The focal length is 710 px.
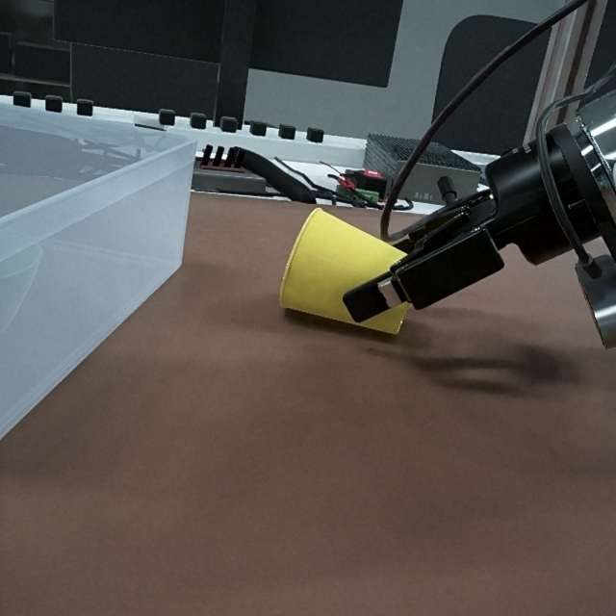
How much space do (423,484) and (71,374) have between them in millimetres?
196

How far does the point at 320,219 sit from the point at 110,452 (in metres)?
0.24

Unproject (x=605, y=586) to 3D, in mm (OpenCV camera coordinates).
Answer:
(122, 114, 290)

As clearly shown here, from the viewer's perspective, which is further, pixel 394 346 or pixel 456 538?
pixel 394 346

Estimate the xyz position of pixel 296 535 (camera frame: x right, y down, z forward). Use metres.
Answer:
(-0.005, 0.093, 0.290)

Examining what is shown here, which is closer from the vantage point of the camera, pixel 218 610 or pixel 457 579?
pixel 218 610

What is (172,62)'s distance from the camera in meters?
2.07

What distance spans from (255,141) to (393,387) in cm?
80.8

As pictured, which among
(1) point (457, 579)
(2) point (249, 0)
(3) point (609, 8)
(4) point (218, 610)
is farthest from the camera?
(3) point (609, 8)

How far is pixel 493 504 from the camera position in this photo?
0.33 metres

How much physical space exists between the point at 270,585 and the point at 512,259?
584mm

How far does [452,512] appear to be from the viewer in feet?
1.05

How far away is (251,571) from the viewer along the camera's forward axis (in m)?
0.27

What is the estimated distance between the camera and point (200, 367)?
418 mm

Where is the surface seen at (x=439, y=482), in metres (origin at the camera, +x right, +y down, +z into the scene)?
(0.063, 0.084, 0.342)

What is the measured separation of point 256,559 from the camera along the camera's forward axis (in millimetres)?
273

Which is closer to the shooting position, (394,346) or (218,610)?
(218,610)

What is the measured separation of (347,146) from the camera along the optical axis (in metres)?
1.22

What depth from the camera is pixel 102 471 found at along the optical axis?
0.31m

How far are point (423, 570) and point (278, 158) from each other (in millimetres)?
957

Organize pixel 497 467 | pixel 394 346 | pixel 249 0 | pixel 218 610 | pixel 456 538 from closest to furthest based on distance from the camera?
pixel 218 610, pixel 456 538, pixel 497 467, pixel 394 346, pixel 249 0

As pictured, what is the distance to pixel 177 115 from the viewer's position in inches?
83.20

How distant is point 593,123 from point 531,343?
183mm
